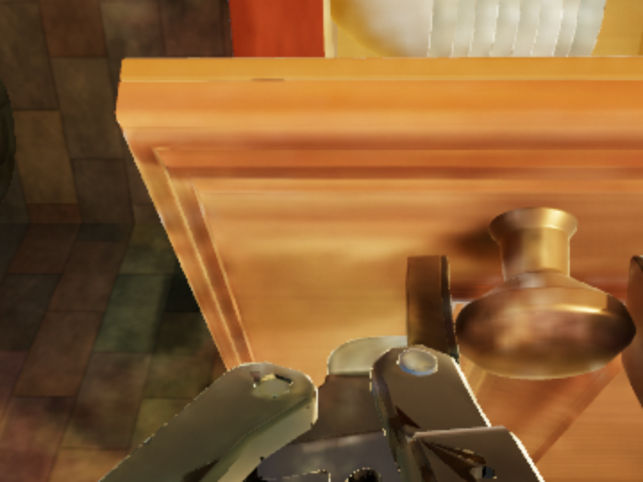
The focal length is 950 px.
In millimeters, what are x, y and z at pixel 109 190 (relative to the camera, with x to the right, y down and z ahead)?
(-199, -48, 884)

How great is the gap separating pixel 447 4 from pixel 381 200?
0.373 m

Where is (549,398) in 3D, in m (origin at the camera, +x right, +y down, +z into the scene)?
(0.072, 0.050, 0.301)

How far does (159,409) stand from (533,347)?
589 mm

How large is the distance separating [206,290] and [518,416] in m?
0.155

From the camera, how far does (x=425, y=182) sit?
0.157 metres

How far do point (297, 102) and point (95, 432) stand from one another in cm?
58.6

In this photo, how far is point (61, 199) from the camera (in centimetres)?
89.2

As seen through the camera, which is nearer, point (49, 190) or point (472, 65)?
point (472, 65)

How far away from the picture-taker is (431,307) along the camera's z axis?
0.145 metres

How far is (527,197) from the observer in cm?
15.8

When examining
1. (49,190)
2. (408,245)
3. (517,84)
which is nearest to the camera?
(517,84)

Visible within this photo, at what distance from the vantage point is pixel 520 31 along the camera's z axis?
1.718ft

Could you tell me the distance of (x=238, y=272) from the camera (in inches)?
7.54

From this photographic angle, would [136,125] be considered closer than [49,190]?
Yes

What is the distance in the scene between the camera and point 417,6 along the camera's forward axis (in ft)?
1.676

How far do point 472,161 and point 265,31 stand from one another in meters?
0.242

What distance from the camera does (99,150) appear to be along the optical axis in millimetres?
859

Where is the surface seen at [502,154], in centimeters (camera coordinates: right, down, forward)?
(2.9, -1.4, 15.3)

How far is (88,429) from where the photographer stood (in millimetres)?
694

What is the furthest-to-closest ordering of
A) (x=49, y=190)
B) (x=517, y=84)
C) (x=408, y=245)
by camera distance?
1. (x=49, y=190)
2. (x=408, y=245)
3. (x=517, y=84)
